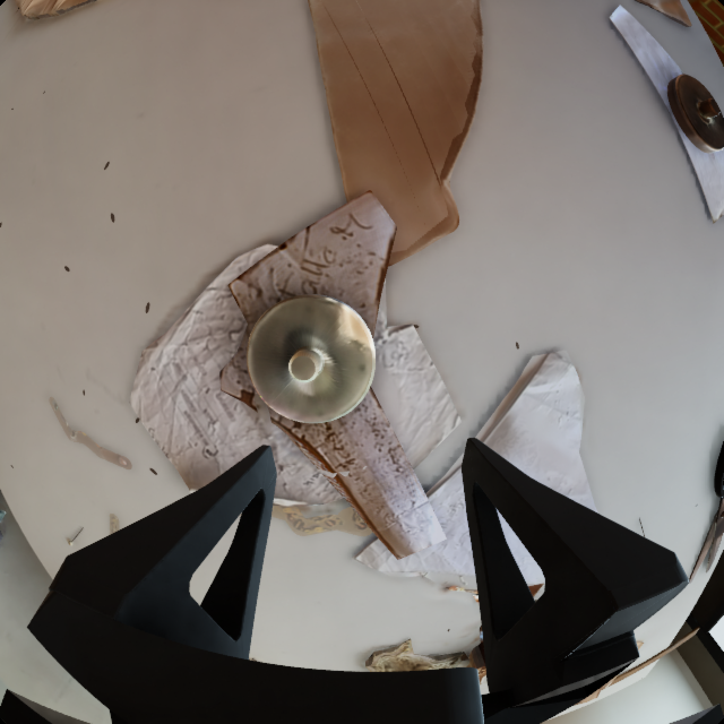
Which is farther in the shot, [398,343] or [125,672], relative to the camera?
[398,343]

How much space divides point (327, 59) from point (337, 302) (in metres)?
0.15

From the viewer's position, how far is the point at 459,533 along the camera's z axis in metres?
0.22

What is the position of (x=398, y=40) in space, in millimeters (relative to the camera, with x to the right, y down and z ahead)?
(22, -197, 149)

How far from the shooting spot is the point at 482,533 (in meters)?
0.09

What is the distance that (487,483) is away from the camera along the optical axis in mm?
86

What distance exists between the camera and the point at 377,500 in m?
0.21

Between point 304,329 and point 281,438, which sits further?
point 281,438

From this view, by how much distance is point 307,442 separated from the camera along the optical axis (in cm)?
20.3

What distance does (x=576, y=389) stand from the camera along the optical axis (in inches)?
7.56

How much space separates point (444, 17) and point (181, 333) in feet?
0.87

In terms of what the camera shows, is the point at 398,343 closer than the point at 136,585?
No

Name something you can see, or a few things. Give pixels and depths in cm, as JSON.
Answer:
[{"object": "metal weight", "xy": [317, 384], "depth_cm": 18.1}, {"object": "large brown fabric", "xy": [380, 96], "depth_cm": 16.0}]

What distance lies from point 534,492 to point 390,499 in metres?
0.15

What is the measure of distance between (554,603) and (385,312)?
0.16 meters

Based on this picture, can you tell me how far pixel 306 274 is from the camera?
18.2 centimetres

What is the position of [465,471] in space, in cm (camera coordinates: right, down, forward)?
(3.4, 3.6, 10.7)

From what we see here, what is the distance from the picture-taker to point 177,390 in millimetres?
201
